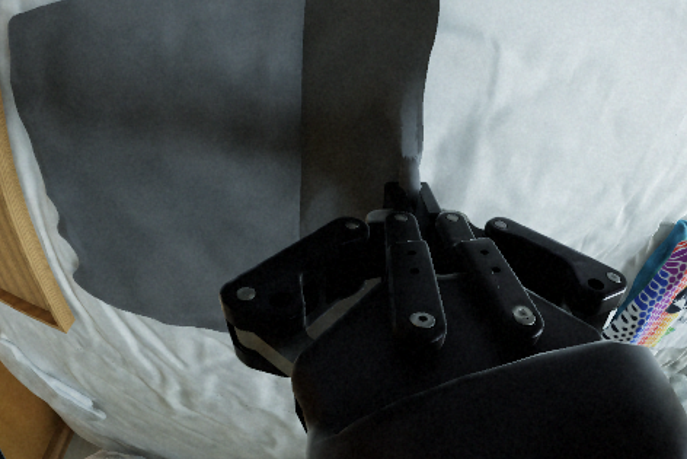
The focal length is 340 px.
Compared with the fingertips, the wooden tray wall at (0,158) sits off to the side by 33.8 cm to the left.
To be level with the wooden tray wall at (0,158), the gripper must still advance 3.3 cm.
